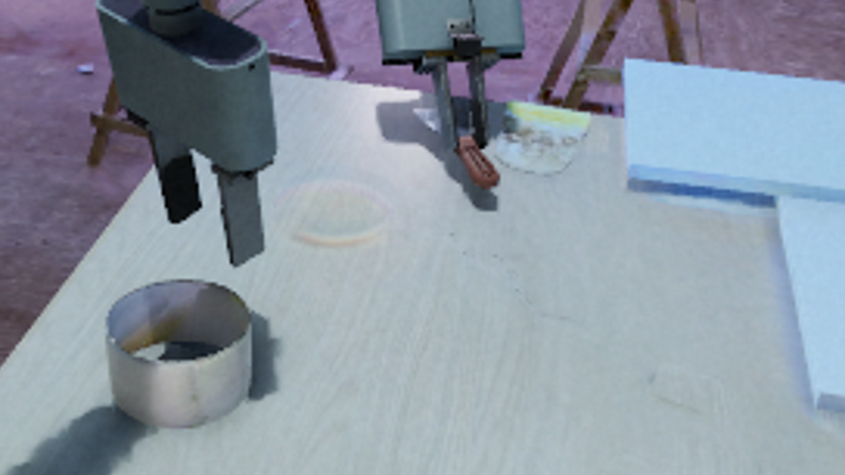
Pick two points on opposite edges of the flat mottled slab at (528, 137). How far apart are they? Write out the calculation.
Physical size ≈ 8.7 cm
Edge pixels: (500, 133), (577, 146)
Apparent size = √((577 − 500)² + (146 − 133)²) = 78 px
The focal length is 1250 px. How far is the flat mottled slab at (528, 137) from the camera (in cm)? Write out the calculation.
Distance from the camera = focal length × physical size ÷ apparent size = 1250 × 8.7 ÷ 78 = 139.4 cm
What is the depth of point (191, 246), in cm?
119.0
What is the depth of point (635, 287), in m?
1.17
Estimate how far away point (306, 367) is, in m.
1.04
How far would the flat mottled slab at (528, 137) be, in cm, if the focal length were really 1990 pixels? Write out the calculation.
Distance from the camera = focal length × physical size ÷ apparent size = 1990 × 8.7 ÷ 78 = 222.0 cm
